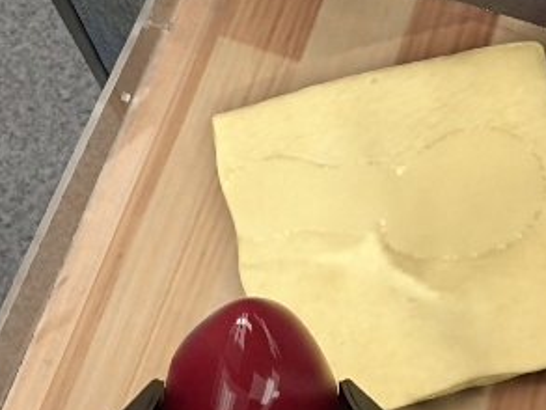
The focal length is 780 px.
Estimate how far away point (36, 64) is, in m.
0.940
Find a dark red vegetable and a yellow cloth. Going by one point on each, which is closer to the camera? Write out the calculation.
Dark red vegetable: at (256, 396), depth ≈ 14.9 cm
Yellow cloth: at (446, 217), depth ≈ 24.8 cm
Compare the depths: 14.9 < 24.8
Closer to the camera: dark red vegetable
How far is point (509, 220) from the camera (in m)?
0.247
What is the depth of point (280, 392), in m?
0.150
